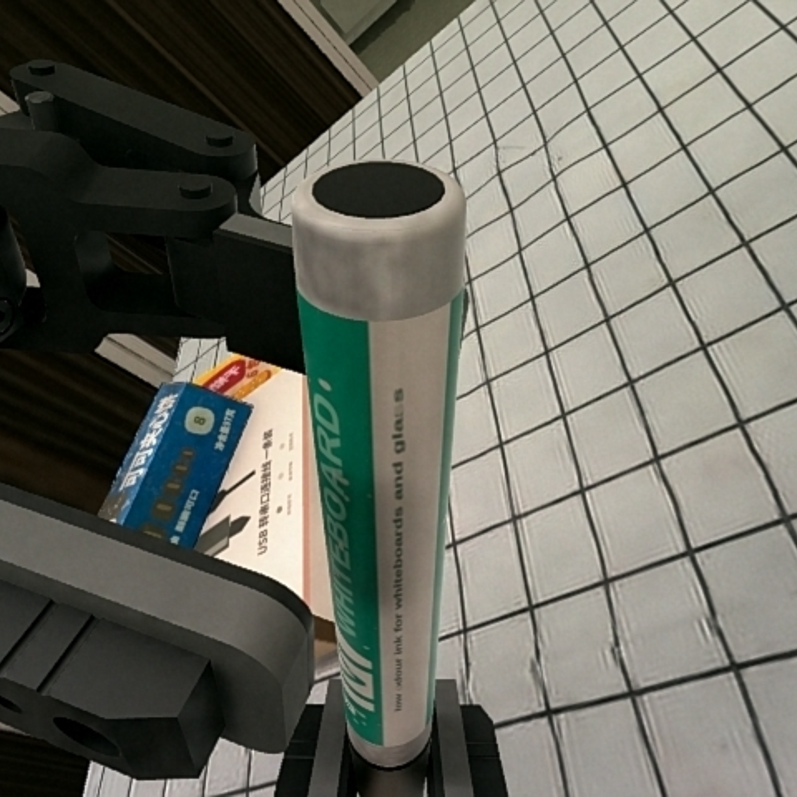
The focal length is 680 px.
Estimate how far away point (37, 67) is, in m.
0.132
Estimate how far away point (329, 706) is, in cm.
13.9
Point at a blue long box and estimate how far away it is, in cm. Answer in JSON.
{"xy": [166, 452], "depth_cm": 45.6}
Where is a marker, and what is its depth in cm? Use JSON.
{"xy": [354, 278], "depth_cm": 5.5}
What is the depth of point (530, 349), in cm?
40.5
